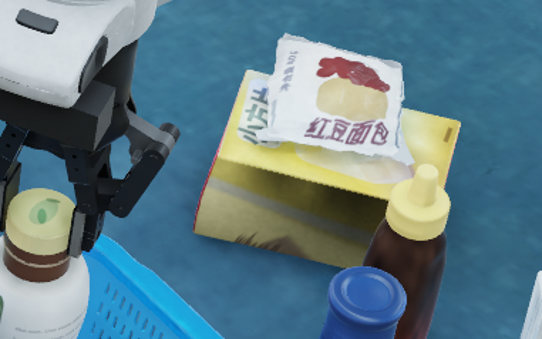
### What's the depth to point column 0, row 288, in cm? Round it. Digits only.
203

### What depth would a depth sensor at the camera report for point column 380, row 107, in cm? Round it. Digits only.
250

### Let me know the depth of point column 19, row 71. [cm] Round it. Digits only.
184

